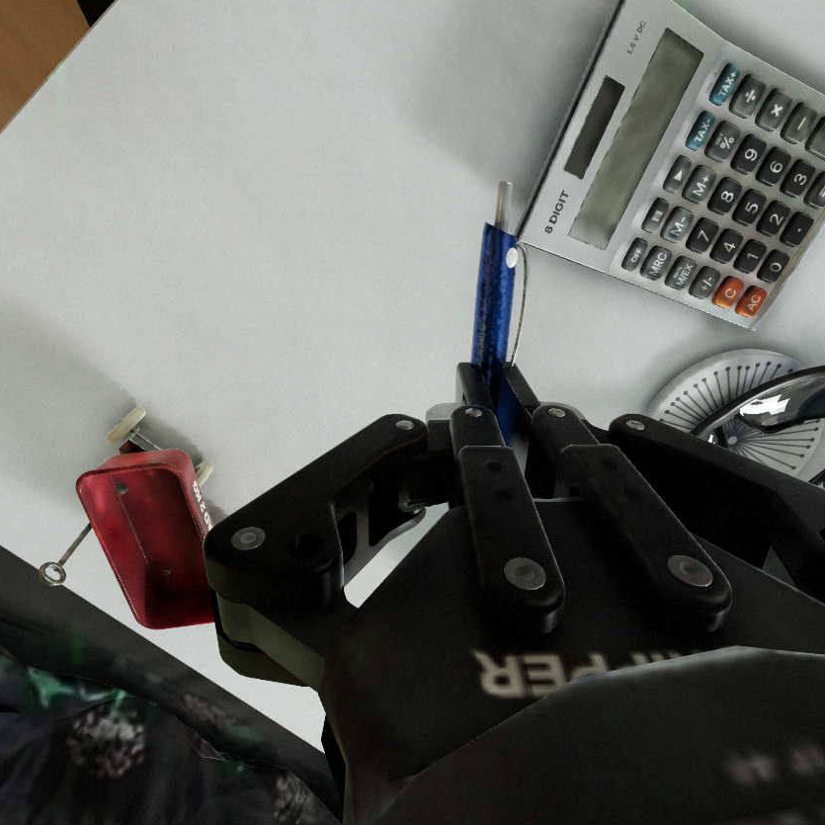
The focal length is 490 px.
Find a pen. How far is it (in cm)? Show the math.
Position in the image: (493, 257)
Endpoints: (475, 293), (527, 298)
Size in the image = √((527 − 475)² + (298 − 293)²) = 52 px
Physical size ≈ 1.6 cm
Distance from the camera = focal length × physical size / size in the image = 490 × 1.6 / 52 = 15.1 cm
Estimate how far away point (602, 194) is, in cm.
20.6
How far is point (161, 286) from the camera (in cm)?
23.1
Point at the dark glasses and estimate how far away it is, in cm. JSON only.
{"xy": [753, 410], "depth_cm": 26.4}
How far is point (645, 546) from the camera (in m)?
0.078
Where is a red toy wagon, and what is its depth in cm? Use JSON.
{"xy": [158, 497], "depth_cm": 24.6}
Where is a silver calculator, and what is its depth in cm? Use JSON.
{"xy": [719, 173], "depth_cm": 21.3}
